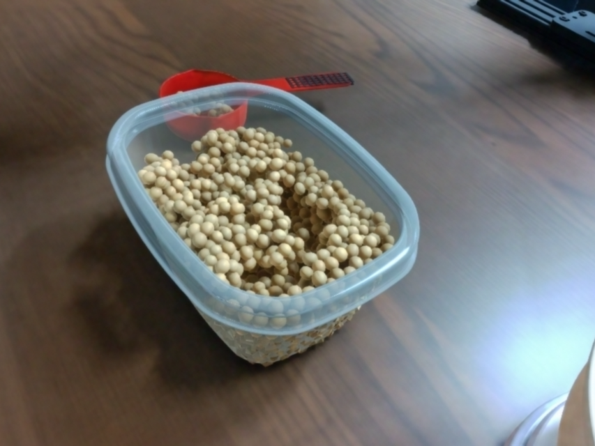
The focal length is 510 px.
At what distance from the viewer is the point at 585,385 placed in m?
0.154

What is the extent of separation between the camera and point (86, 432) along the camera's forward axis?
9.07 inches

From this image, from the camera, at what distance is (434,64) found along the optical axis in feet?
1.690

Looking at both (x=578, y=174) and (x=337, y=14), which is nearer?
(x=578, y=174)

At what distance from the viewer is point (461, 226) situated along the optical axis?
0.351 meters

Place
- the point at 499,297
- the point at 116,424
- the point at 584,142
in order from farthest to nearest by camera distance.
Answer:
1. the point at 584,142
2. the point at 499,297
3. the point at 116,424

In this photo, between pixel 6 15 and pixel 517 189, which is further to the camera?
pixel 6 15

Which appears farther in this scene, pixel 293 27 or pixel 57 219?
pixel 293 27

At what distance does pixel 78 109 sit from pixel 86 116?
0.011m

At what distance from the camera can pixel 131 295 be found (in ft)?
0.931

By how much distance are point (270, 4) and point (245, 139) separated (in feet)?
1.086

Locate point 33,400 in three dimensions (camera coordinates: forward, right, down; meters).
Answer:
(0.238, -0.121, 0.082)

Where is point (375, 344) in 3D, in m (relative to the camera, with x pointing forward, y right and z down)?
(0.277, 0.043, 0.066)

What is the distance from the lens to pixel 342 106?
0.442m

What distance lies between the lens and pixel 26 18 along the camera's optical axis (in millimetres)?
490

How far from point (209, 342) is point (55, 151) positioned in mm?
191

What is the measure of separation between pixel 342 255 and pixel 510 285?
14.2 cm

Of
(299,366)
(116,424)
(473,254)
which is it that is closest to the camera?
(116,424)

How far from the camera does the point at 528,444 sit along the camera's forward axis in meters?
0.212

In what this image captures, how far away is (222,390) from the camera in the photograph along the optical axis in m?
0.250

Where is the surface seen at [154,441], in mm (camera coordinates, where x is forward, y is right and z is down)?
(231, -64, 98)

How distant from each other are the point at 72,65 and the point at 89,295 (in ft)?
0.819

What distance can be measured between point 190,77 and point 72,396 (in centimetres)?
25.2
